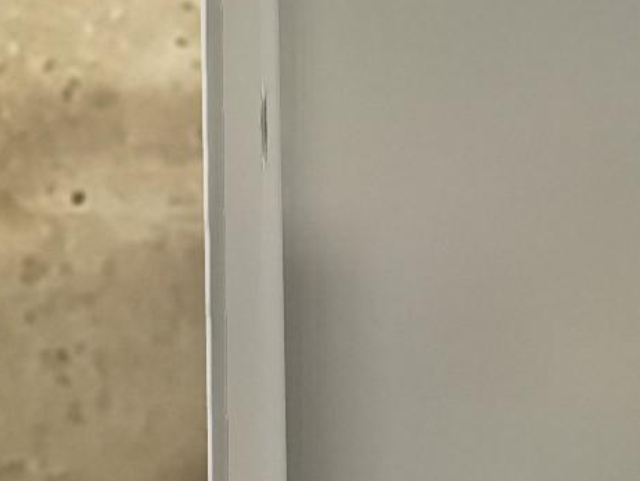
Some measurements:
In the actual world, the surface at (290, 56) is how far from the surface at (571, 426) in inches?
2.9 inches
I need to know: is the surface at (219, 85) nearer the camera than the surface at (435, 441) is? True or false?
true
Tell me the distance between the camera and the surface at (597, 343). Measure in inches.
6.2 inches
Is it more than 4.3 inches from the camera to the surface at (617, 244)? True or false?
true
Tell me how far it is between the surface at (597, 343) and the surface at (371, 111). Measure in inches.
2.0 inches
